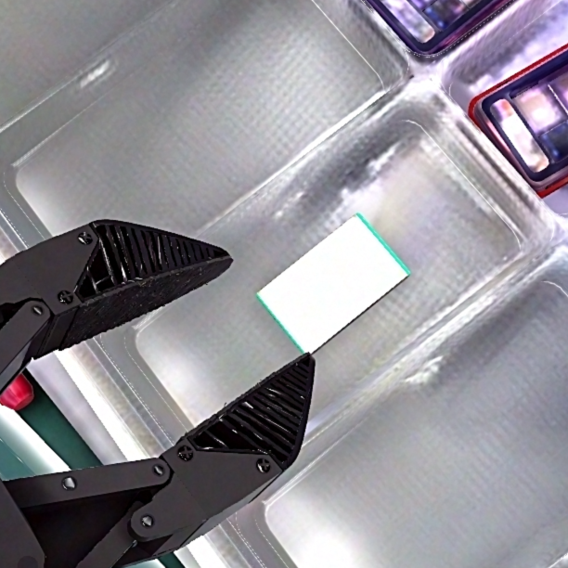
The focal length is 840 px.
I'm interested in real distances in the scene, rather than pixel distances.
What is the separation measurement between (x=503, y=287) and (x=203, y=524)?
0.16m

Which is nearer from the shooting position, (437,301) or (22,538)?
(22,538)

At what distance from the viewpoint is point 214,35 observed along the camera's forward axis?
0.39 meters

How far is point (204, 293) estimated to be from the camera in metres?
0.36

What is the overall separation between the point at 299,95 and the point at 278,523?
0.18 m

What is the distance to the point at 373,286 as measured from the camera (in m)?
0.35

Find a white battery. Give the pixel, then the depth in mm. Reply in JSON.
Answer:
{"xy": [343, 280], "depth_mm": 351}

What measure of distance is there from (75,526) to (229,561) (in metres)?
0.13

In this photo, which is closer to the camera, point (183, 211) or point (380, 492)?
point (380, 492)

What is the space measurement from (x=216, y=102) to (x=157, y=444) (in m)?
0.15

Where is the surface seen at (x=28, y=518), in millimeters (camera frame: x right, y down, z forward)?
(-67, 61, 219)

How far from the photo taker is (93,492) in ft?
0.73

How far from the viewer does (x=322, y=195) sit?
366mm

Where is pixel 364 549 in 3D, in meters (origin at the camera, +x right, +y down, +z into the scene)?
(0.032, 0.107, 0.333)

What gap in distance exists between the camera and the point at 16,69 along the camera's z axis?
0.39 meters

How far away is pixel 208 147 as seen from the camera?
14.74 inches

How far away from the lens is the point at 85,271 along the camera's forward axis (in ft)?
0.86

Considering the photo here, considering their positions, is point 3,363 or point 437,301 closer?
point 3,363
